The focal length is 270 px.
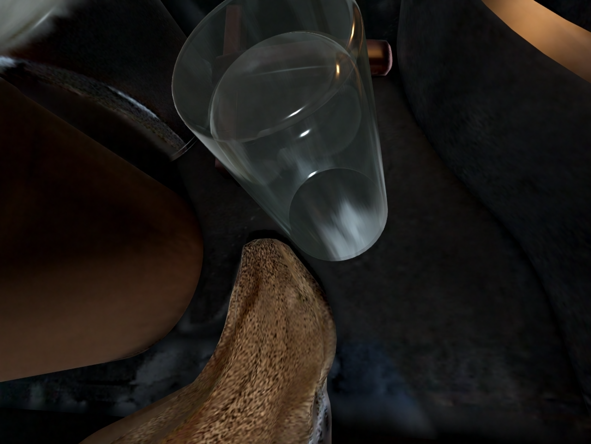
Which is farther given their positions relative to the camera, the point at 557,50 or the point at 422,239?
the point at 422,239

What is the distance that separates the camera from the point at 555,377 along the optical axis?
0.11m

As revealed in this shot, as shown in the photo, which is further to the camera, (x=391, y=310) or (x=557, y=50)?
(x=391, y=310)

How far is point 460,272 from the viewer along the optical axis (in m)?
0.14

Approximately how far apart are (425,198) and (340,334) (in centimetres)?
8.9

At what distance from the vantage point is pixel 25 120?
0.320 feet

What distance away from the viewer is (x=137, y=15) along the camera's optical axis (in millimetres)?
158

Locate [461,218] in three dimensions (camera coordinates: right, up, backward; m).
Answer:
(0.088, 0.002, -0.144)

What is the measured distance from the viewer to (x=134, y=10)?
0.511ft

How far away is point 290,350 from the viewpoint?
0.11m

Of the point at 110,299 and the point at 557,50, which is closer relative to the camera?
the point at 557,50

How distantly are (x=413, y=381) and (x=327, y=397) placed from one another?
0.140ft

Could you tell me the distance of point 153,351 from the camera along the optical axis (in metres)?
0.17

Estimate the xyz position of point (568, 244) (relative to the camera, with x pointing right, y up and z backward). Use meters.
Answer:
(0.106, -0.009, -0.105)

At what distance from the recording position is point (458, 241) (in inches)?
5.53

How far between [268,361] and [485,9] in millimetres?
148

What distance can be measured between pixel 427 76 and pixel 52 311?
19.8cm
